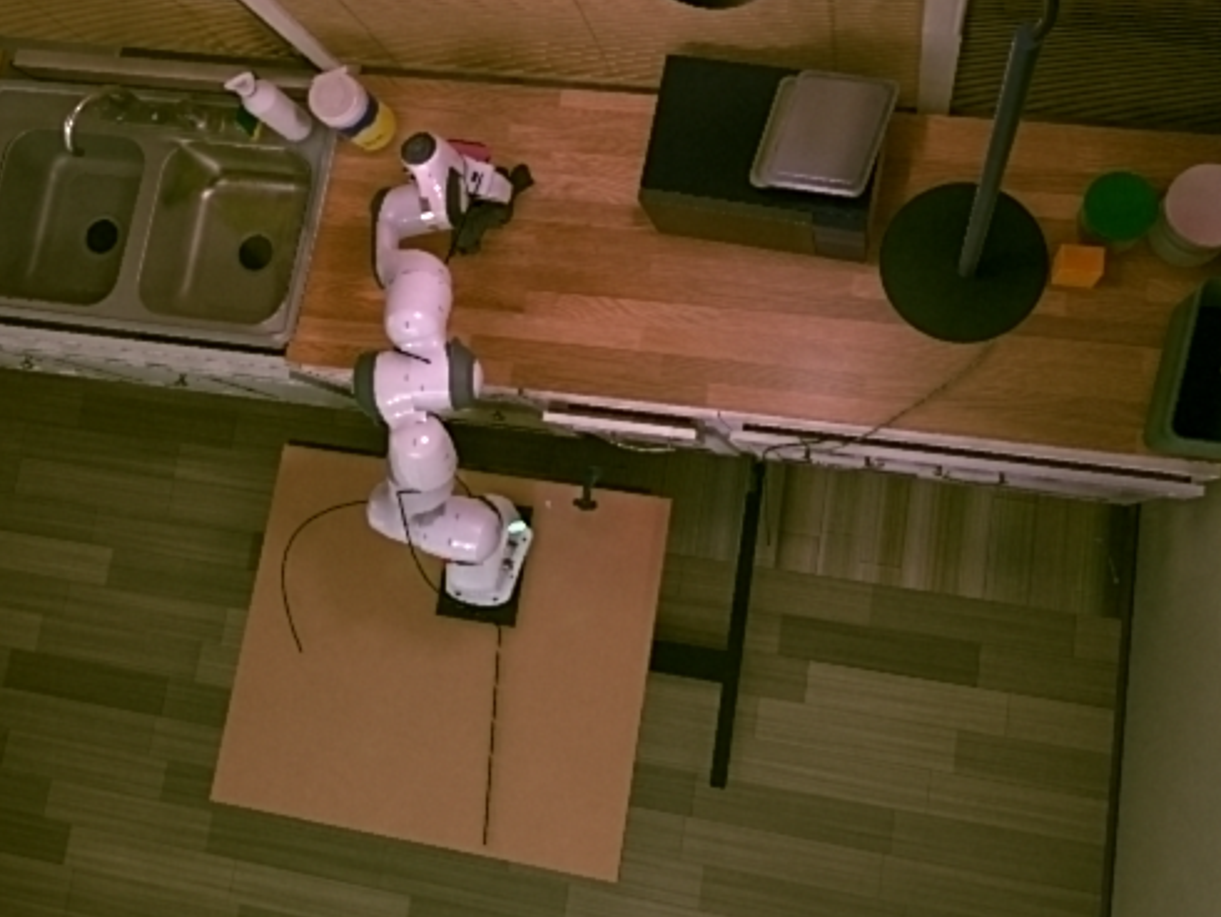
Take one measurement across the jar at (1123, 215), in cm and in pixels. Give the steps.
Real size ≈ 12.5 cm
Opposite edges: (1084, 199), (1150, 227)
Size in the image = sqrt((1150 - 1084)^2 + (227 - 199)^2) = 72 px
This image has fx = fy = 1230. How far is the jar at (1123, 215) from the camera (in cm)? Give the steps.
Distance from the camera = focal length * real size / size in the image = 1230 * 12.5 / 72 = 213.5 cm
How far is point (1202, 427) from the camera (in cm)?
224.7
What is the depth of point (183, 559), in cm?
350.0
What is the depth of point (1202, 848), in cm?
219.3
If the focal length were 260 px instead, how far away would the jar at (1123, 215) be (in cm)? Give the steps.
Distance from the camera = focal length * real size / size in the image = 260 * 12.5 / 72 = 45.1 cm
